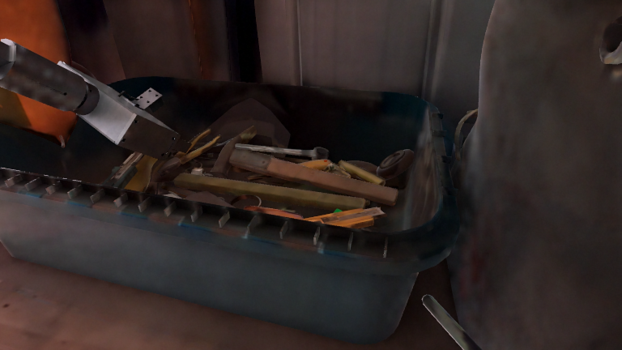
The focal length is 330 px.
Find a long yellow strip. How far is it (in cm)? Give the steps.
Location: (244, 188)
Opposite edges: (174, 179), (365, 206)
Size in pixels = sqrt((365 - 174)^2 + (206 - 179)^2) = 193 px
True size ≈ 31.4 cm
Distance = focal length * true size / size in pixels = 330 * 31.4 / 193 = 53.7 cm
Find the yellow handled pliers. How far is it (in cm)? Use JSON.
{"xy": [174, 163], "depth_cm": 58.6}
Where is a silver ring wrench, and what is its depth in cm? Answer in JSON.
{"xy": [319, 151], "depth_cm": 62.6}
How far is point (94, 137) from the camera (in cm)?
57.9
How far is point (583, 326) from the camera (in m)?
0.18
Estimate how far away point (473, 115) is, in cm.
47.8
